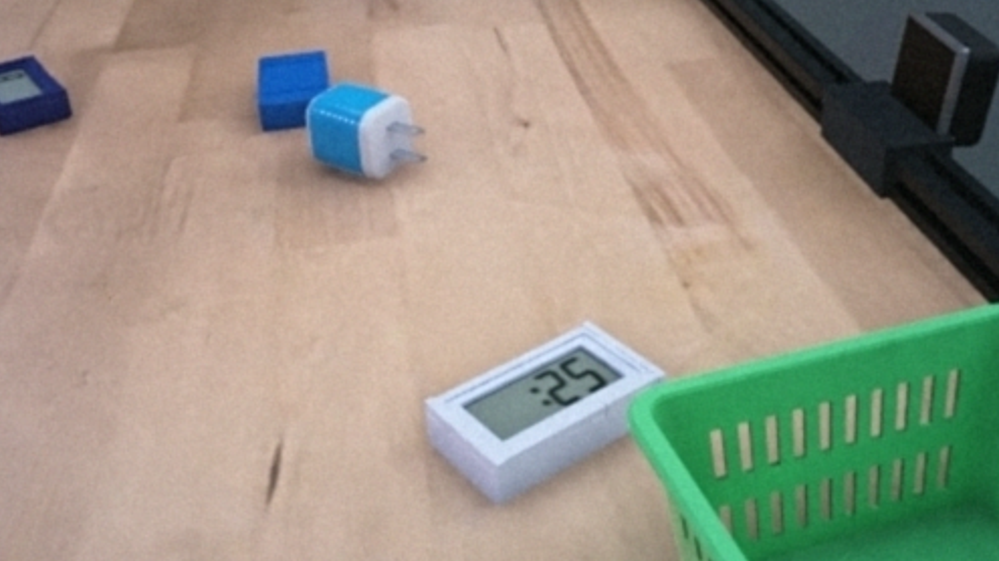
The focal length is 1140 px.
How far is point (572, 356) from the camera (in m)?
0.34
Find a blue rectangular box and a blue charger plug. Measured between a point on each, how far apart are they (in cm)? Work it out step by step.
Blue rectangular box: at (289, 73), depth ≈ 54.6 cm
Blue charger plug: at (356, 128), depth ≈ 46.0 cm
Gap across the image ≈ 5.3 cm
Depth gap = 54.6 - 46.0 = 8.6 cm
Straight-line distance = √(gap across the image² + depth gap²) = √(5.3² + 8.6²) = 10.1 cm
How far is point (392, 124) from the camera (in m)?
0.47
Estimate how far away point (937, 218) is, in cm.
40.8
